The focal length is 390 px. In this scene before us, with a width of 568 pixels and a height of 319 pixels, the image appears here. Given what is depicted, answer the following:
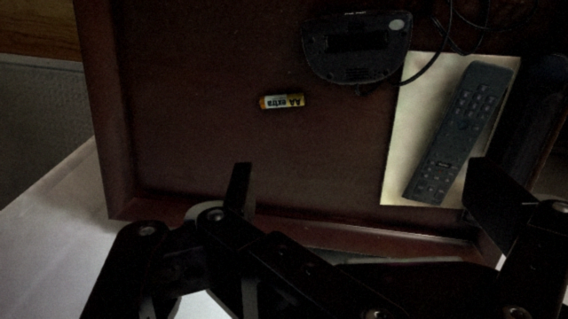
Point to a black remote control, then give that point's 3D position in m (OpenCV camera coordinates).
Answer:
[483,97], at (0.197, -0.062, 0.391)

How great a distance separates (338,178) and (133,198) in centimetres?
27.1

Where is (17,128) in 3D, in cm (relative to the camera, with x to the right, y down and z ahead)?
(-86.5, -10.2, 128.0)

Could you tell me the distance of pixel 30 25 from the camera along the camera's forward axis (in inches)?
43.94

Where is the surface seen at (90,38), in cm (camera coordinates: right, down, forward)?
(-20.2, -12.6, 41.0)

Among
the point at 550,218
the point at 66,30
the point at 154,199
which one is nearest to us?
the point at 550,218

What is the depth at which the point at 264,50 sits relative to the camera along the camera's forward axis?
1.390 feet

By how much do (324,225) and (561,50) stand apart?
12.41 inches

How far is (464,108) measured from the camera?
400 mm

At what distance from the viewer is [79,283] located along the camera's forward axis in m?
0.468

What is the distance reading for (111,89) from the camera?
1.454ft

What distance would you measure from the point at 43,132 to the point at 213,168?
3.420ft

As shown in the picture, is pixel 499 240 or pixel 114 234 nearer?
pixel 499 240

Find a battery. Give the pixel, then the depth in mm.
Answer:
(298, 97), 432 mm

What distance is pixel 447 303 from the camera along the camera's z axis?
3.32 inches

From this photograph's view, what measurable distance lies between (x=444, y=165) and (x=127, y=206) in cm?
39.7

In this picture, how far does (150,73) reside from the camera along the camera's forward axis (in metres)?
0.449

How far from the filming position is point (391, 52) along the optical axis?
0.370m

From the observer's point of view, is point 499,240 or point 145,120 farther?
point 145,120
